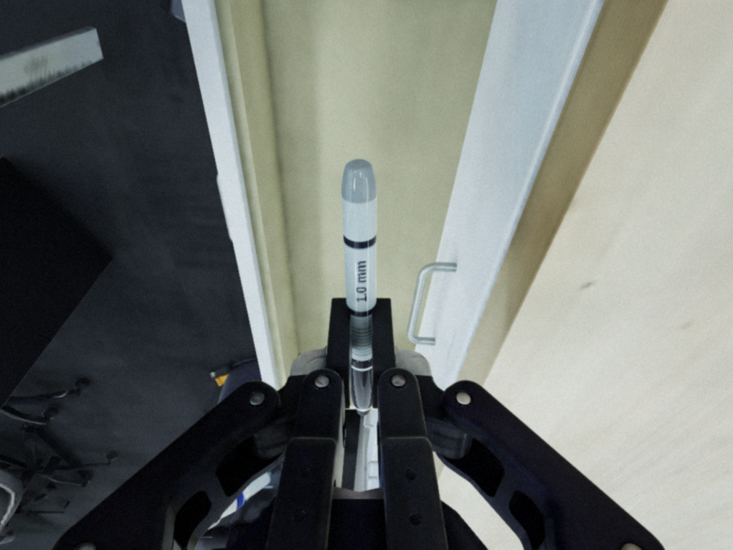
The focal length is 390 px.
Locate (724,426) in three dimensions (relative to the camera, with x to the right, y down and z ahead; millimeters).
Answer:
(244, 103, 268)

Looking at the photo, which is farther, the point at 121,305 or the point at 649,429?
the point at 121,305

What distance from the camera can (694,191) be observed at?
146mm

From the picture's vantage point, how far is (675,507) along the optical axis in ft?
1.242

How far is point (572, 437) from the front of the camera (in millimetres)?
282

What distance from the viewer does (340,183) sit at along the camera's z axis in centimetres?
48.7

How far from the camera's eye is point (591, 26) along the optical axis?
0.151m

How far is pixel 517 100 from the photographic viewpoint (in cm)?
21.8

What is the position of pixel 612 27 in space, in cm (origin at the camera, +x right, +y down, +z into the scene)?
(8.1, -8.2, 13.0)

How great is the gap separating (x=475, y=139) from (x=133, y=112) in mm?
1024

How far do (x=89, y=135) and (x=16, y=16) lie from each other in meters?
0.271

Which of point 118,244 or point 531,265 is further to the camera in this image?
point 118,244

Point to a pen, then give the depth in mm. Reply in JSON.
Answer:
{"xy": [359, 286], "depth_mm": 137}

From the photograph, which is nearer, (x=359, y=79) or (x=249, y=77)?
(x=249, y=77)

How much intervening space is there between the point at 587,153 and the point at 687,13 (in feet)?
0.145

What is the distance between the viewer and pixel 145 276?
1.387 metres

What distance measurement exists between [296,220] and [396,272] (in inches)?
6.60

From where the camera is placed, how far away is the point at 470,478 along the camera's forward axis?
0.116m
